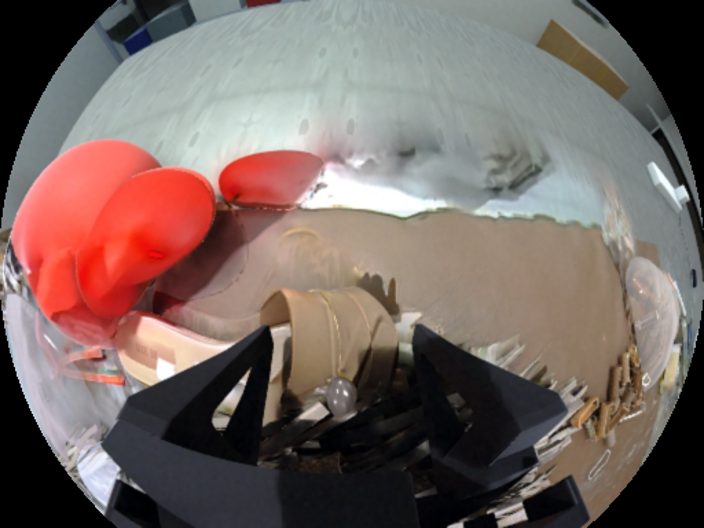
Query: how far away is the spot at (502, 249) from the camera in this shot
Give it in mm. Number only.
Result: 162
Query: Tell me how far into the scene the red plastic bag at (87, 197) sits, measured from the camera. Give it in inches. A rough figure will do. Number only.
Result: 4
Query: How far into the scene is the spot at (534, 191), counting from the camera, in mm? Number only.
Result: 181
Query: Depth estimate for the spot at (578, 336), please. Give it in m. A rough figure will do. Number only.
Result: 0.15
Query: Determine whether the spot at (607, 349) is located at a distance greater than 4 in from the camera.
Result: yes
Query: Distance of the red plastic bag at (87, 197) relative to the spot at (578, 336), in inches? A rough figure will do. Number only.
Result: 16
